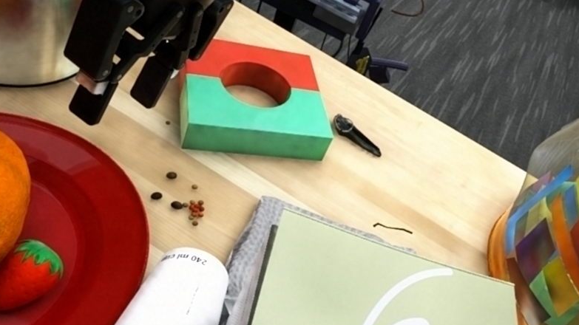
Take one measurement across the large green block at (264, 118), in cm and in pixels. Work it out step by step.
Real size ≈ 15.5 cm
Opposite edges: (180, 111), (329, 124)
Size in pixels = √((329 − 180)² + (124 − 111)²) = 150 px
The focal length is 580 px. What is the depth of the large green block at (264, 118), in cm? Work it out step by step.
Depth = focal length × real size ÷ size in pixels = 580 × 15.5 ÷ 150 = 59.9 cm
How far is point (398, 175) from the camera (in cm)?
67.0
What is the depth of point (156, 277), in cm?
40.8
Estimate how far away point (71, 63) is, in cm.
58.2
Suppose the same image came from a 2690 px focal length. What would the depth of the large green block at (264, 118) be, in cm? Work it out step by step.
Depth = focal length × real size ÷ size in pixels = 2690 × 15.5 ÷ 150 = 278.0 cm
